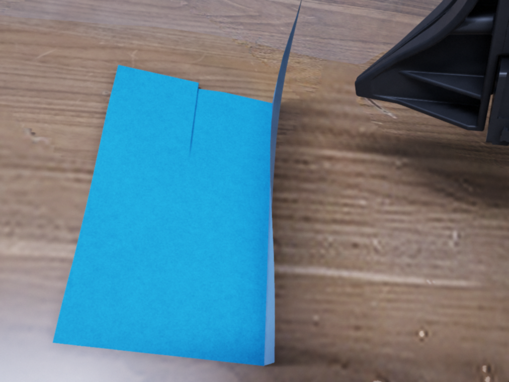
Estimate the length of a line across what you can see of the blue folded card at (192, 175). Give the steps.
True span: about 13.8 cm
Edges: (94, 168), (273, 182)
Span in the image = sqrt((273 - 94)^2 + (182 - 168)^2) = 180 px
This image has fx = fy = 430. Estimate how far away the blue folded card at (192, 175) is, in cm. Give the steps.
Distance = focal length * true span / span in the image = 430 * 13.8 / 180 = 33.0 cm
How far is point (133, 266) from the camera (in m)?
0.299
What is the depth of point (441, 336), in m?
0.320
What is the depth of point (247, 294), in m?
0.305
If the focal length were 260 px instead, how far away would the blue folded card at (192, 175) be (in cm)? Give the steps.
Distance = focal length * true span / span in the image = 260 * 13.8 / 180 = 19.9 cm
